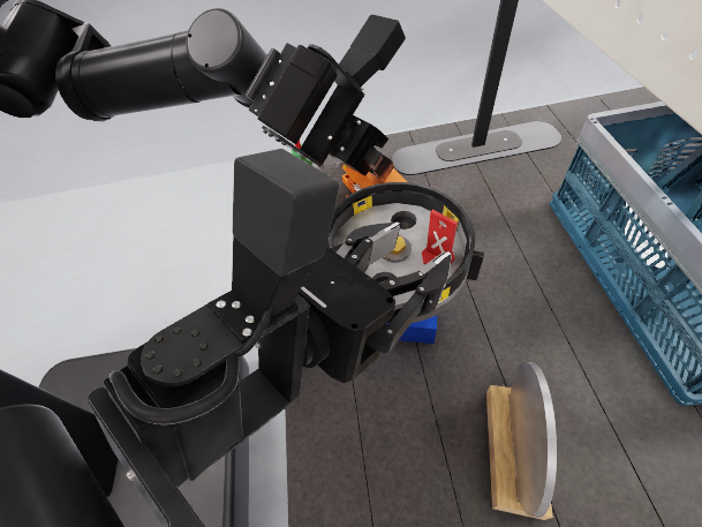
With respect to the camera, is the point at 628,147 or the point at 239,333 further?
the point at 628,147

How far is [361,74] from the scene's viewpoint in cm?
43.9

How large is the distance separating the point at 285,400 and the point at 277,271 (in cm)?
13.2

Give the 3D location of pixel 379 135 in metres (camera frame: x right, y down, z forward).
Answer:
(0.030, -0.155, 0.482)

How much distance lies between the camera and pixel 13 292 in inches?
57.59

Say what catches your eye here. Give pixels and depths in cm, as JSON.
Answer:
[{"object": "teal crate", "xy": [694, 329], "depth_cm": 42.3}, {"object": "disc", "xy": [529, 474], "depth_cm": 35.8}]

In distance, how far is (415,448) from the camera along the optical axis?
0.438m

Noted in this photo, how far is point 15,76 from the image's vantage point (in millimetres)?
382

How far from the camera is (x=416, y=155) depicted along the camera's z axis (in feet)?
2.327

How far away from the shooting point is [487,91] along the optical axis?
620 mm

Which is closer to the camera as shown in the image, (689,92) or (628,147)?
(689,92)

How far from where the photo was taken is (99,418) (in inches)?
6.87

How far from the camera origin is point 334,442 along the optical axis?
17.50 inches

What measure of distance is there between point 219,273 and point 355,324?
4.276ft

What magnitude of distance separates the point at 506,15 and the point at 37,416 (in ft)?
2.090

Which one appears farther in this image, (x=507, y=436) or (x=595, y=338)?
(x=595, y=338)

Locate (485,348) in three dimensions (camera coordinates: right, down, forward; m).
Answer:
(0.153, 0.100, 0.498)

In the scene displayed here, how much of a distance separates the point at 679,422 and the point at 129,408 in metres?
0.511
